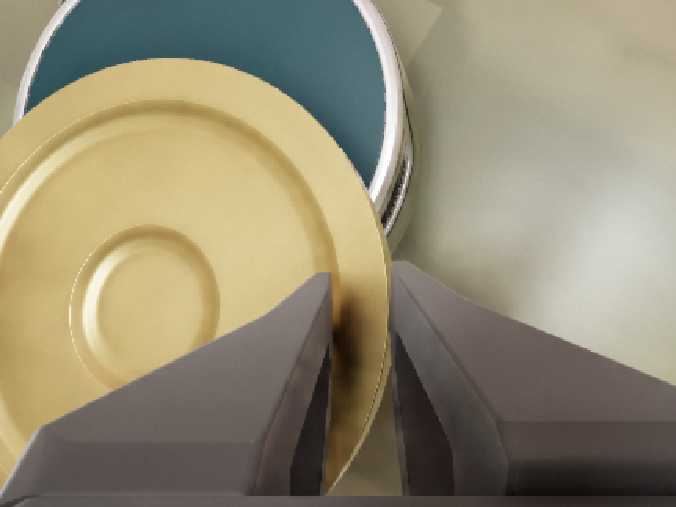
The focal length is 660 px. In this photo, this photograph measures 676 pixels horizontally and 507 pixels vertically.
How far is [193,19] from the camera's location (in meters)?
0.172

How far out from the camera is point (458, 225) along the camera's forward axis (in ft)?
0.657

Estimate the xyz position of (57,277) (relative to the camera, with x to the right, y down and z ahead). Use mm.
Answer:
(-64, 5, 152)

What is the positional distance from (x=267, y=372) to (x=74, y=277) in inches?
3.92

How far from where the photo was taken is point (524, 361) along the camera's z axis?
62 mm

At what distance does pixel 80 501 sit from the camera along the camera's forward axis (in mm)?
46

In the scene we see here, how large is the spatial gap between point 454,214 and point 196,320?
91 mm

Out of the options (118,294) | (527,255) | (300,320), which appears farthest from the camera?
(527,255)

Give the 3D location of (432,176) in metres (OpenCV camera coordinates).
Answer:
(0.029, -0.024, 0.204)

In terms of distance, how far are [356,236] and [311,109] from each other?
1.83 inches

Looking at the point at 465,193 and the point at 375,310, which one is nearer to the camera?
the point at 375,310

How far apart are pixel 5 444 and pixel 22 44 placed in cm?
15.8

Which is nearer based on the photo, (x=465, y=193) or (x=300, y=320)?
(x=300, y=320)

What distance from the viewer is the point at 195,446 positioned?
5.1 centimetres

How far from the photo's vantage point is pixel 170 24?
173 millimetres

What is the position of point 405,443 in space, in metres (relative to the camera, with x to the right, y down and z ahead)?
(0.010, 0.029, 0.103)

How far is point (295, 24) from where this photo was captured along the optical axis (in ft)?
0.542

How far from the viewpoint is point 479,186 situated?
0.657ft

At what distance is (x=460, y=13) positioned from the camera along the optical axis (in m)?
0.207

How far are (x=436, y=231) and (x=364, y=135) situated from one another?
0.178 feet

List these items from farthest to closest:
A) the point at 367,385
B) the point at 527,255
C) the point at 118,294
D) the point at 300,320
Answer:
1. the point at 527,255
2. the point at 118,294
3. the point at 367,385
4. the point at 300,320

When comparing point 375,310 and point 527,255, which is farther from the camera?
point 527,255

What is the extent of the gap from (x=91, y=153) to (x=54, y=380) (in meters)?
0.052
